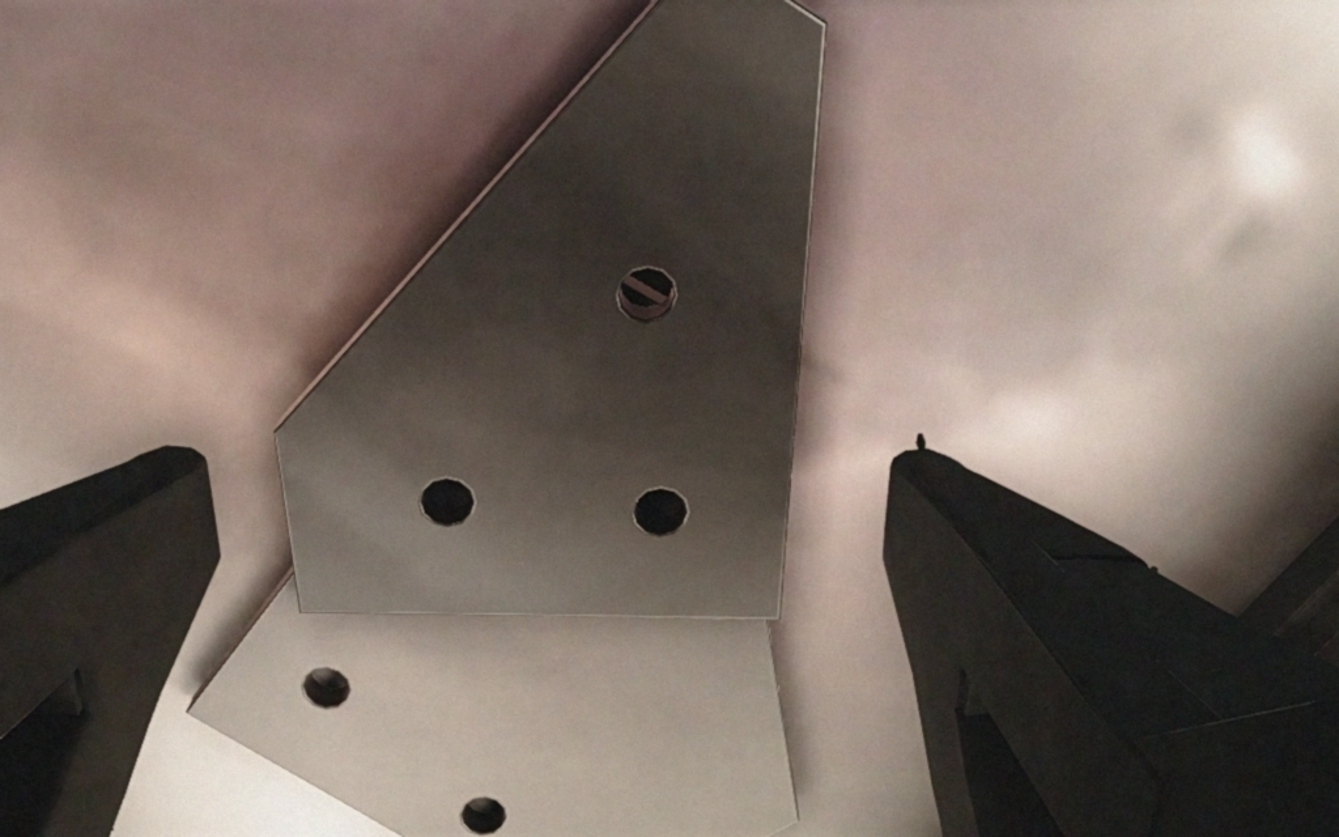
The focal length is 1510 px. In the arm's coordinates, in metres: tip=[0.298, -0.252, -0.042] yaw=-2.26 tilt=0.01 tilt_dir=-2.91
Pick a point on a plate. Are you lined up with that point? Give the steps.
Plate: pixel (645, 398)
Going straight down, the gripper lands at: (552, 489)
Offset right in the picture ≈ 0.008 m
Offset up in the picture ≈ 0.009 m
Picture right, in the arm's axes = (cos(yaw), sin(yaw)) = (cos(-2.26), sin(-2.26)) = (-0.636, -0.772)
Picture up, in the arm's axes = (-sin(yaw), cos(yaw)) = (0.772, -0.636)
Move = offset right × picture right + offset up × picture up = 0.008 × (-0.636, -0.772) + 0.009 × (0.772, -0.636) = (0.002, -0.012) m
Goal = tip + move = (0.298, -0.252) + (0.002, -0.012) = (0.300, -0.264) m
Distance to move = √(0.002² + (-0.012)²) = 0.012 m
Lined up (within 0.02 m)? 0.012 < 0.02, so yes
